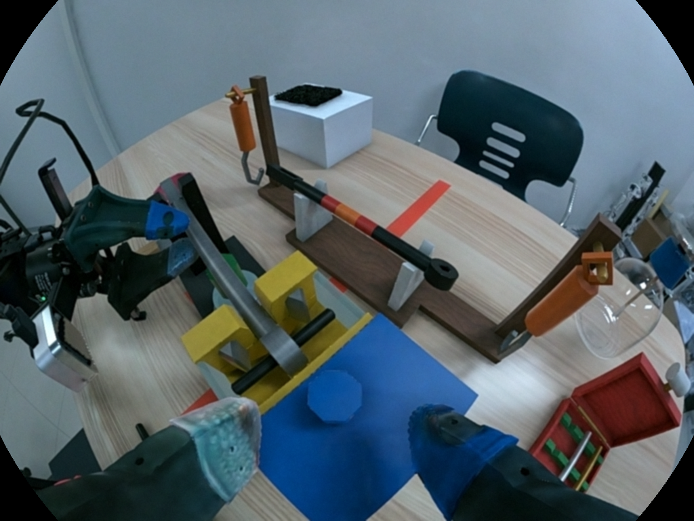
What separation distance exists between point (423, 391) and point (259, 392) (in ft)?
0.279

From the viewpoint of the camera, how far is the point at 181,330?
0.712 feet

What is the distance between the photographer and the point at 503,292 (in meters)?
0.245

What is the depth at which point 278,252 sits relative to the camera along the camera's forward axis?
10.80 inches

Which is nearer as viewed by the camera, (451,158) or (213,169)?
(213,169)

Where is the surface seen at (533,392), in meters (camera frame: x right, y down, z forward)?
(0.169, 0.119, 0.180)

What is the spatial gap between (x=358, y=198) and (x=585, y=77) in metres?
1.139

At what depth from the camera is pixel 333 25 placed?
0.602 m

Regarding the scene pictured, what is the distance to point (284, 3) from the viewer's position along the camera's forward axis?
53.3 cm

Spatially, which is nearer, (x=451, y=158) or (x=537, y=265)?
(x=537, y=265)

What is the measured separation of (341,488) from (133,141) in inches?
56.53

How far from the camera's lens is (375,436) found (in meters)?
0.082

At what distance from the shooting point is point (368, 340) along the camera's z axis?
4.16 inches

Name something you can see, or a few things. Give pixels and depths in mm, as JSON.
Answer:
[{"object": "bar", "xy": [287, 357], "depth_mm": 111}, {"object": "pin", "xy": [267, 365], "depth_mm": 115}, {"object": "banded rod", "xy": [435, 277], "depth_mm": 178}]

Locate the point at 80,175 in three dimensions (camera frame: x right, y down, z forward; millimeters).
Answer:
(-1597, -511, 978)

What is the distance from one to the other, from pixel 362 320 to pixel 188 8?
1072 millimetres

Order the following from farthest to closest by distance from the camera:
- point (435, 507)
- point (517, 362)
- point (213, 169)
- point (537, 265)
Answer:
point (213, 169), point (537, 265), point (517, 362), point (435, 507)

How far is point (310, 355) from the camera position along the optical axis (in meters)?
0.146
